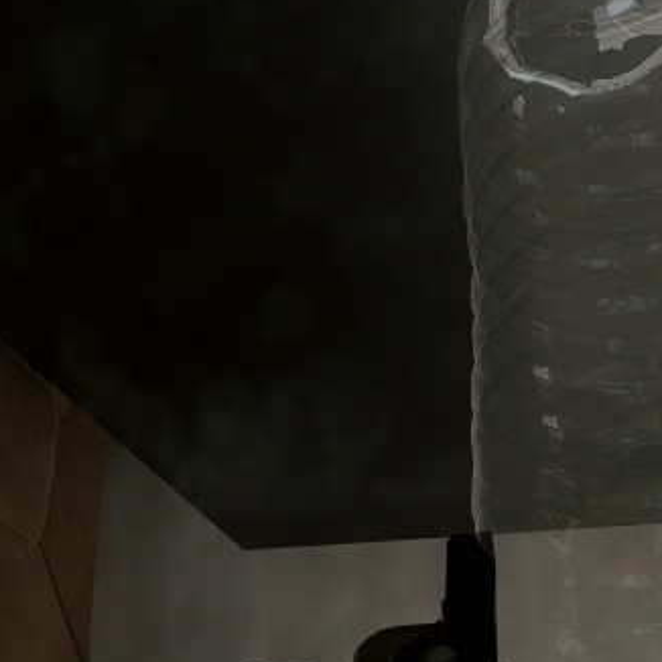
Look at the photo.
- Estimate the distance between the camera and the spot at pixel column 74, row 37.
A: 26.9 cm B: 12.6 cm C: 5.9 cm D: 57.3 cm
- A
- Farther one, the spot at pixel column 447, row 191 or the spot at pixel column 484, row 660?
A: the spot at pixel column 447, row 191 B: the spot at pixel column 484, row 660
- A
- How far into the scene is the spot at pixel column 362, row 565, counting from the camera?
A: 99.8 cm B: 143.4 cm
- A
